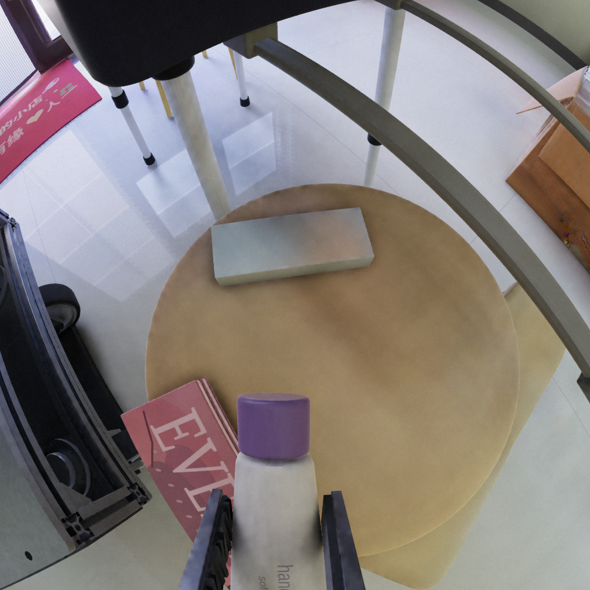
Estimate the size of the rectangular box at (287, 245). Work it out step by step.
Real size: about 11.4 cm
Endpoints: (213, 256), (368, 235)
Size in pixels = sqrt((368 - 213)^2 + (256 - 235)^2) = 156 px
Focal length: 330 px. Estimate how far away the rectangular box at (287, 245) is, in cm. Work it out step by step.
Distance from the camera = focal length * real size / size in pixels = 330 * 11.4 / 156 = 24.1 cm
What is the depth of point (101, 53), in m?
0.12
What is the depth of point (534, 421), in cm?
55.5
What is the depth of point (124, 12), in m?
0.10
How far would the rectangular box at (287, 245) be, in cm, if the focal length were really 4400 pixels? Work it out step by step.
Distance from the camera = focal length * real size / size in pixels = 4400 * 11.4 / 156 = 321.5 cm
